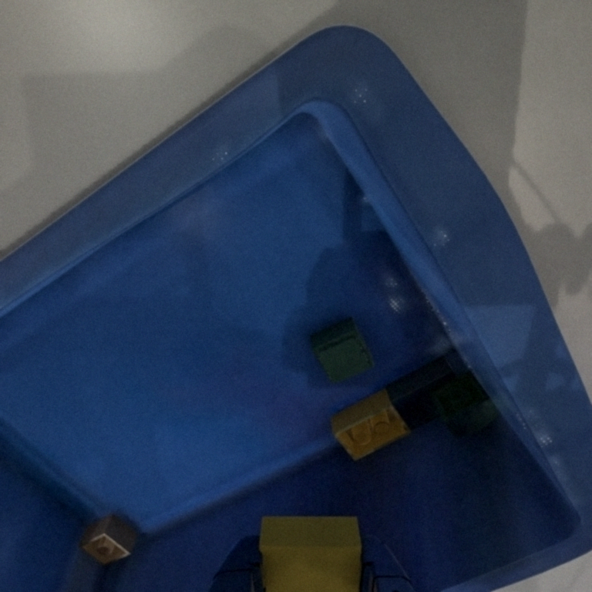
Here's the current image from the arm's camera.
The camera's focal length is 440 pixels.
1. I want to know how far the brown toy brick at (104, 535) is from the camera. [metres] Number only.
0.180
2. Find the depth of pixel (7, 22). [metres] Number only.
0.114
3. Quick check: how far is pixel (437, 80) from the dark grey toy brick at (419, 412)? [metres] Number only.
0.106
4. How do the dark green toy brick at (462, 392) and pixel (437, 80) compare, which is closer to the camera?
pixel (437, 80)
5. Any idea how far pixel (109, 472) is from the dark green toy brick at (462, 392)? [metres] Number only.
0.141
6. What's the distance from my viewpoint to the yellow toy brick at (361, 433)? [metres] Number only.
0.165
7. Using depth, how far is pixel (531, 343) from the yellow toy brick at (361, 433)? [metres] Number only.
0.094
